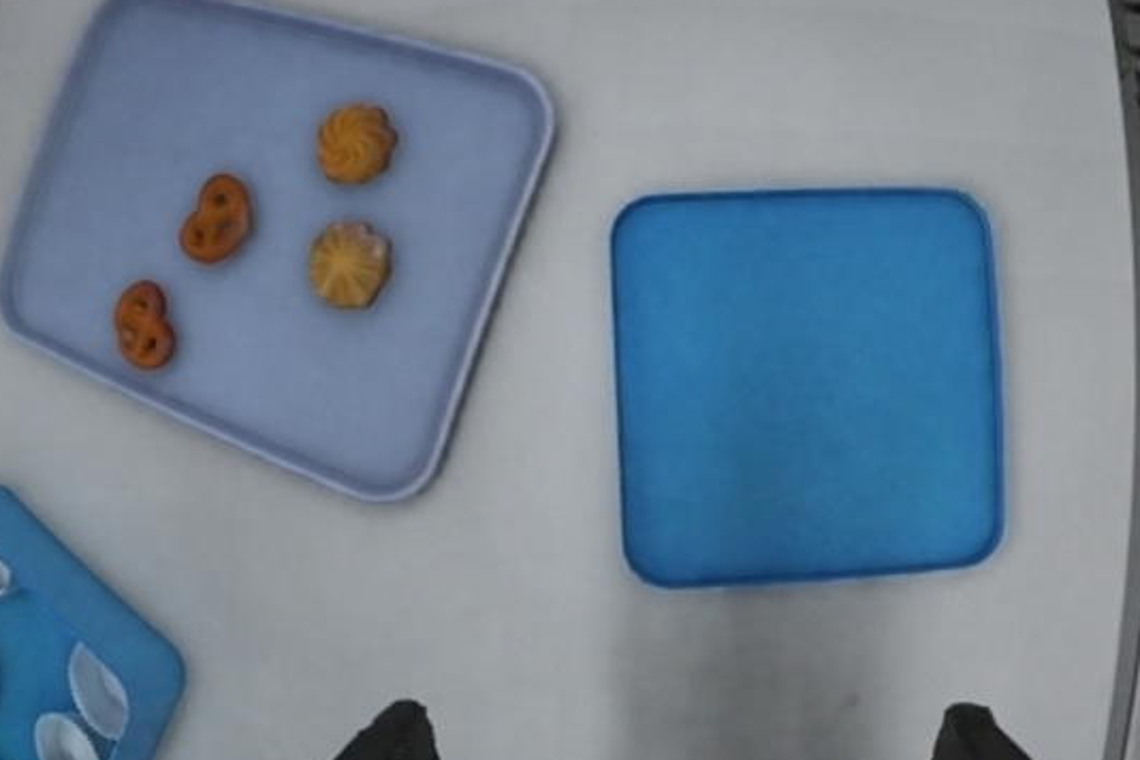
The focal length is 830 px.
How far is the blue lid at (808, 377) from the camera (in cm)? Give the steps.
Physical size ≈ 19.0 cm
Opposite edges: (800, 188), (817, 582)
Size in pixels = sqrt((817 - 800)^2 + (582 - 188)^2) = 394 px
Distance = focal length * physical size / size in pixels = 830 * 19.0 / 394 = 40.0 cm
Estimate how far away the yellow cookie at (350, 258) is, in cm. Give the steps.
Physical size ≈ 4.2 cm
Opposite edges: (350, 222), (350, 309)
Size in pixels = 309 - 222 = 87 px
Distance = focal length * physical size / size in pixels = 830 * 4.2 / 87 = 40.1 cm
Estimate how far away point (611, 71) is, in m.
0.395
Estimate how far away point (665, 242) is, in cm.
39.2
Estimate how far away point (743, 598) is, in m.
0.388
